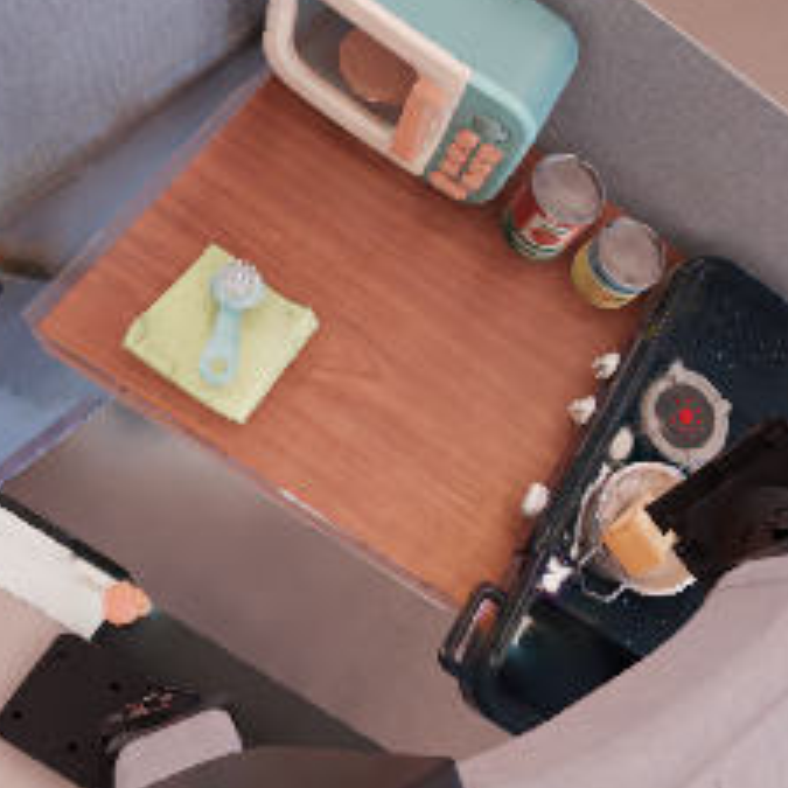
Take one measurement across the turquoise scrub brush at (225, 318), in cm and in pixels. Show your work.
True size: about 10.0 cm
Edges: (203, 381), (246, 262)
Apparent size = sqrt((246 - 203)^2 + (381 - 262)^2) = 127 px
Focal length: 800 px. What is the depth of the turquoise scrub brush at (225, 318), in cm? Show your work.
Distance = focal length * true size / apparent size = 800 * 10.0 / 127 = 63.0 cm
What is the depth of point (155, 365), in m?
0.594
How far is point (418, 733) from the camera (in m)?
1.252
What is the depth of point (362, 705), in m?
1.239
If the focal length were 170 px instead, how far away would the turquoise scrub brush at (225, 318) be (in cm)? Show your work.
Distance = focal length * true size / apparent size = 170 * 10.0 / 127 = 13.4 cm
